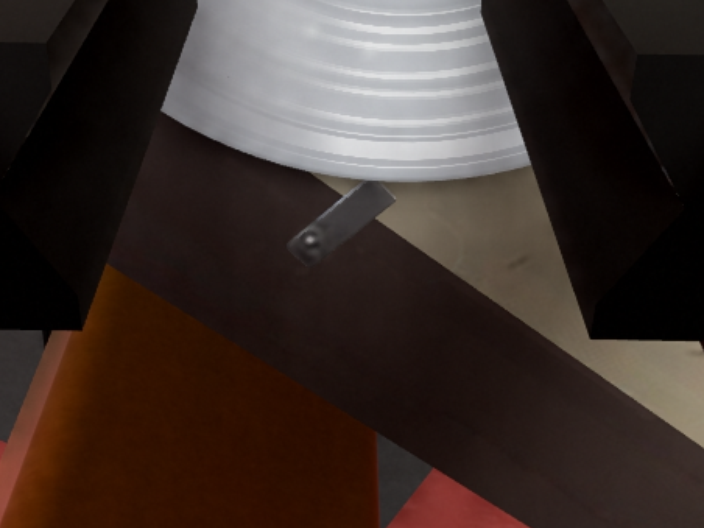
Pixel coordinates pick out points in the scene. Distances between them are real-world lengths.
The straight-line distance between the spot at (x=634, y=259) and the spot at (x=296, y=489) is 41 centimetres.
The spot at (x=634, y=259) sits 7 centimetres from the camera.
The photo places the spot at (x=98, y=61) at a depth of 9 centimetres.
From where the picture was taken, the spot at (x=164, y=14) is about 11 centimetres away.
The spot at (x=296, y=489) appears at a camera distance of 47 centimetres.
Measured point to point, the spot at (x=86, y=359) and the spot at (x=164, y=14) are 38 centimetres apart.
The spot at (x=243, y=500) lies at roughly 45 centimetres from the camera.
In camera coordinates, the spot at (x=598, y=41) has a depth of 7 centimetres.
